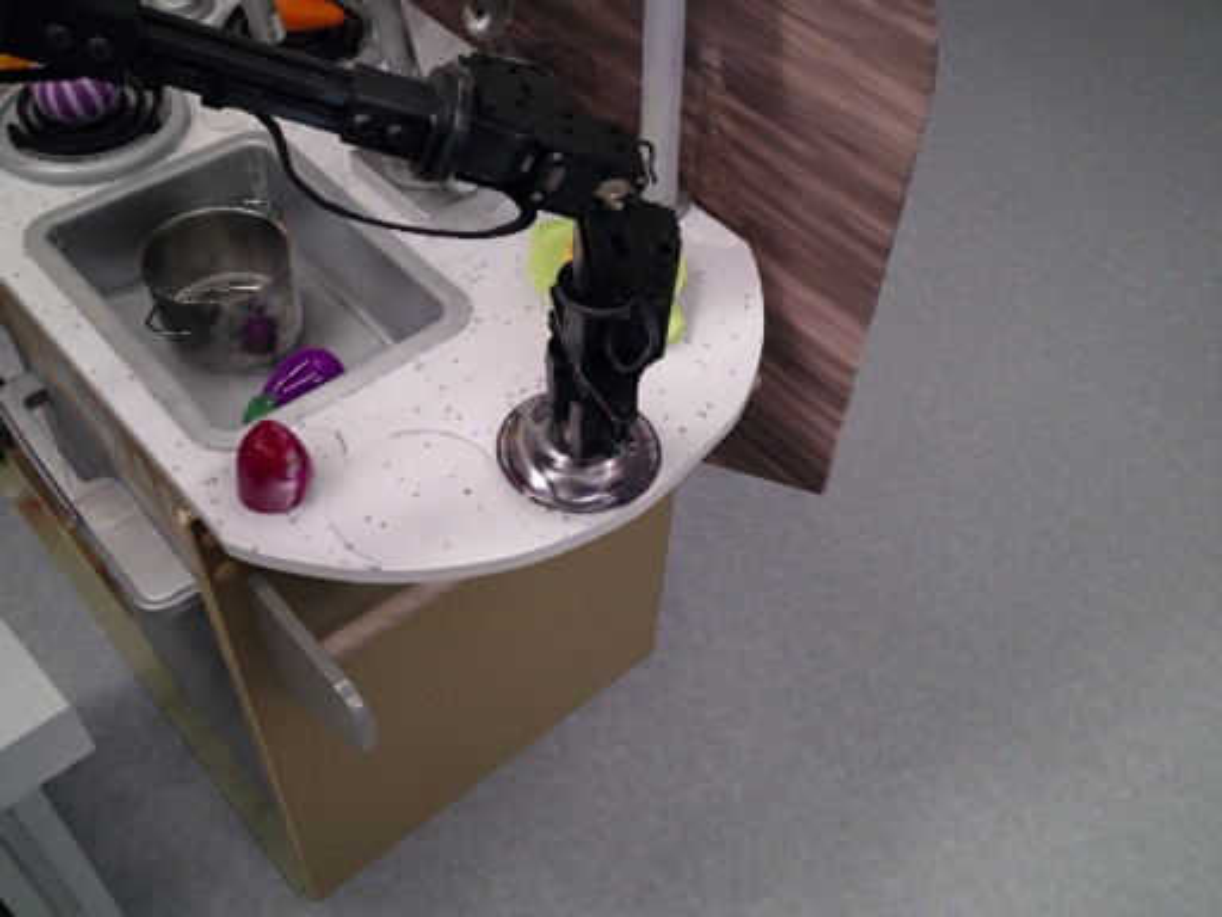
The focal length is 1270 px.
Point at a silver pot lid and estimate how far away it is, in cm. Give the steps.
Position in the image: (542, 476)
Edge pixels: (496, 441), (658, 474)
Span in the image = sqrt((658 - 496)^2 + (474 - 441)^2) = 165 px
Actual span: about 9.0 cm
Depth = focal length * actual span / span in the image = 1270 * 9.0 / 165 = 69.3 cm
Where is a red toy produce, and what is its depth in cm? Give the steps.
Position in the image: (278, 478)
Edge pixels: (275, 420), (275, 513)
Span in the image = 513 - 420 = 93 px
Actual span: about 5.0 cm
Depth = focal length * actual span / span in the image = 1270 * 5.0 / 93 = 68.3 cm
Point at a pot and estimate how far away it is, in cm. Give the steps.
Position in the image: (242, 311)
Edge pixels: (207, 207), (231, 374)
Span in the image = sqrt((231 - 207)^2 + (374 - 207)^2) = 169 px
Actual span: about 11.2 cm
Depth = focal length * actual span / span in the image = 1270 * 11.2 / 169 = 84.2 cm
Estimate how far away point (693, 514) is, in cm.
136.4
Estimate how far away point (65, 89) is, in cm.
81.0
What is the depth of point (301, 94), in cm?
49.0
